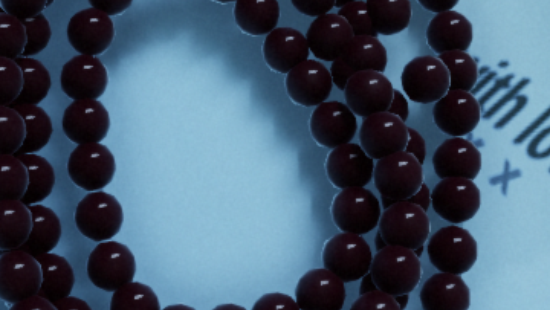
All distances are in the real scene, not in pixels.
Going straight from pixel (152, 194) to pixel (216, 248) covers 1.0cm.
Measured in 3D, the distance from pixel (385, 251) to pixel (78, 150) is 3.6cm.
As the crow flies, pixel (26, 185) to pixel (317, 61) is 3.7cm.
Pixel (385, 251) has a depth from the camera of 11.9cm.
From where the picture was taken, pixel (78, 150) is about 12.1cm away.
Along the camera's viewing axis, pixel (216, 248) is 12.8cm out.
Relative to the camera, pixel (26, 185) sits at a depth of 11.5cm.
